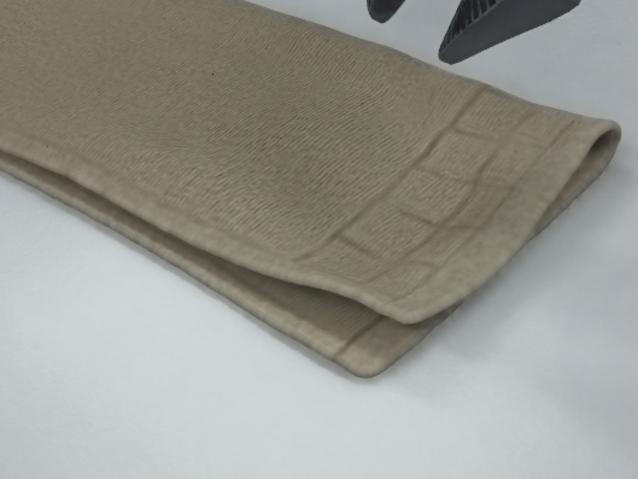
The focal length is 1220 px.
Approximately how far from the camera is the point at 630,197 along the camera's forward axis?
508mm

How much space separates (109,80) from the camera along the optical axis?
1.954 feet

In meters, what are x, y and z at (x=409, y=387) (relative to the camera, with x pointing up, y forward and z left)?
(-0.053, 0.438, -0.032)

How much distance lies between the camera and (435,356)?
0.448 metres

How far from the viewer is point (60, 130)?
0.556 meters

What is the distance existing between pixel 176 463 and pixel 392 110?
20.7cm

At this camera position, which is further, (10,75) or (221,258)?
(10,75)

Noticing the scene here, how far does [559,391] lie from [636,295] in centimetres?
5.9

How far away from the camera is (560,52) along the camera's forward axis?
598 mm

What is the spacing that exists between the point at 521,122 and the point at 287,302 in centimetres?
13.8

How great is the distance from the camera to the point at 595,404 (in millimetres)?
424

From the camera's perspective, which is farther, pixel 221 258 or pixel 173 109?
pixel 173 109

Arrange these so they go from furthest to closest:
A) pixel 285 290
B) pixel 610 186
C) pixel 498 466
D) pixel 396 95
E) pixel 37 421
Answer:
1. pixel 396 95
2. pixel 610 186
3. pixel 285 290
4. pixel 37 421
5. pixel 498 466

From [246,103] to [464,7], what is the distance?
0.158 m

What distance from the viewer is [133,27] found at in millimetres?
637

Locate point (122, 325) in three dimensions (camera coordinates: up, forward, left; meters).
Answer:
(-0.033, 0.476, 0.077)

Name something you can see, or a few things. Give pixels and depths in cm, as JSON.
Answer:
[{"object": "long brown towel", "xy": [217, 169], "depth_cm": 51.9}]

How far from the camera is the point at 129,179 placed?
1.716ft
